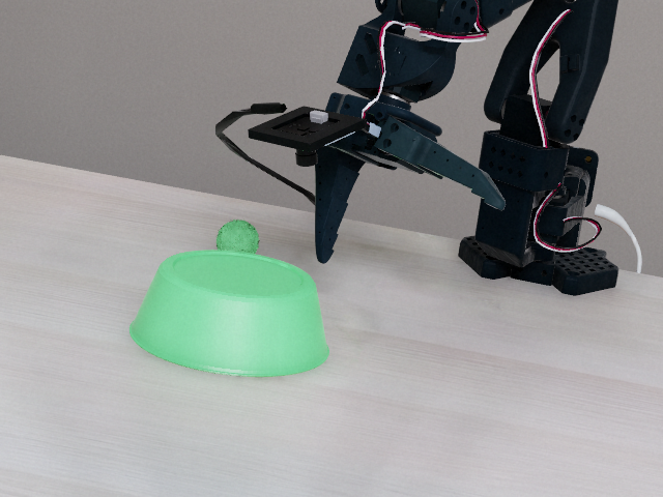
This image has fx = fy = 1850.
The distance from the camera to the green bowl at [221, 333] comes out to 100.1 cm.
The distance from the camera to the spot at pixel [497, 250] comes out to 122.5 cm.
Measured from the camera, the spot at pixel [290, 344] is 101.5 cm away.
